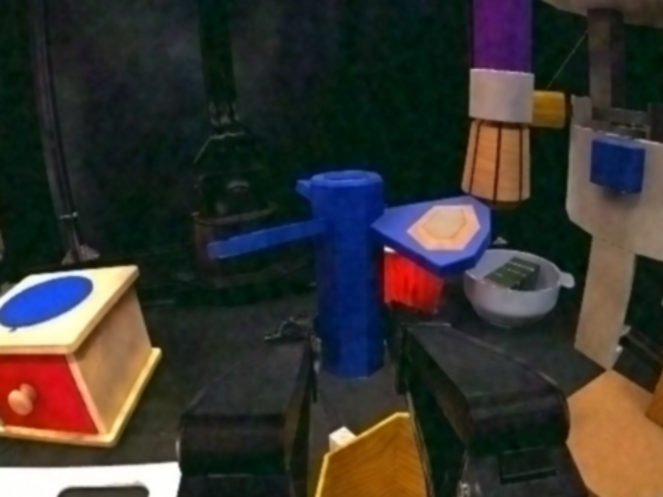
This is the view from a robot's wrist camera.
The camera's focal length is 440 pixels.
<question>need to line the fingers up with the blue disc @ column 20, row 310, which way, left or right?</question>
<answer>Left.</answer>
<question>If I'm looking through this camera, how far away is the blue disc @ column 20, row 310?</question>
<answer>327 millimeters.</answer>
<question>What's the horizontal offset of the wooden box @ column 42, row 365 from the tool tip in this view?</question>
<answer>Left: 238 millimeters.</answer>
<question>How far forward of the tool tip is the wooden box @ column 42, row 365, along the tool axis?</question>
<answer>108 millimeters.</answer>
